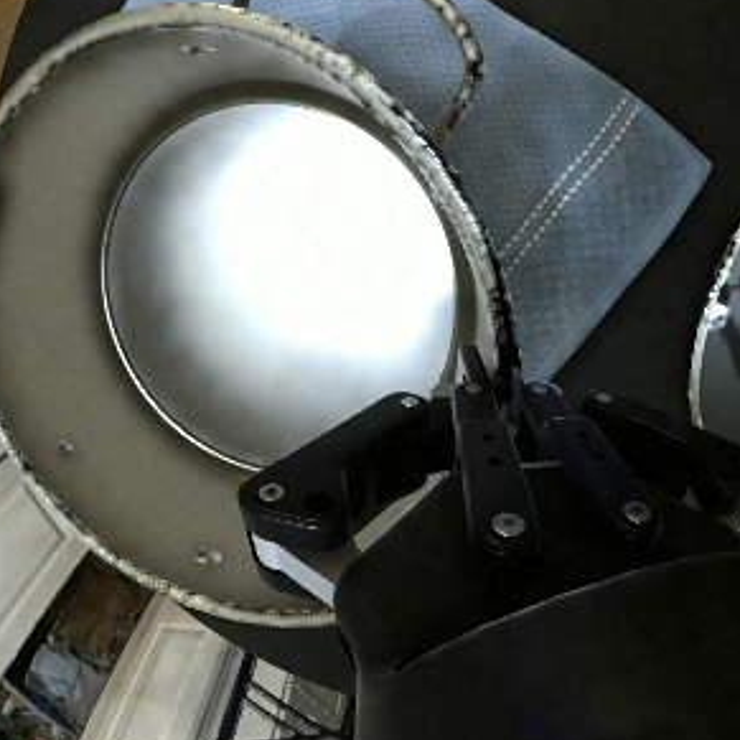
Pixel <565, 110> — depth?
~175mm
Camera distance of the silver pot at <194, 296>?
~242mm
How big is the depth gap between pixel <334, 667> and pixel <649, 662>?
~403mm
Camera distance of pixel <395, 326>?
~227mm
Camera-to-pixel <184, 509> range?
~249mm
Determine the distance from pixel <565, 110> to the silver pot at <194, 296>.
~219mm
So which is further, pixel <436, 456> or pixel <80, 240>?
pixel <80, 240>
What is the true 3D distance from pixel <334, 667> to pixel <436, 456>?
~443mm
